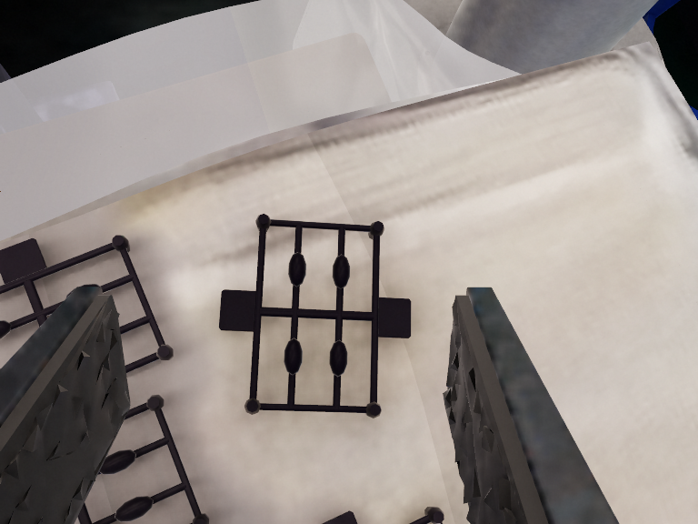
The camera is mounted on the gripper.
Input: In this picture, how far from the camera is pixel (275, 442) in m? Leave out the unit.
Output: 0.213
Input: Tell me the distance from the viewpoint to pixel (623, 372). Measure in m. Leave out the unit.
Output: 0.232
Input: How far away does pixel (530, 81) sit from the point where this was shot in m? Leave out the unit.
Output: 0.254
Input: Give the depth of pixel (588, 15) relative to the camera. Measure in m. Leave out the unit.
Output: 0.565
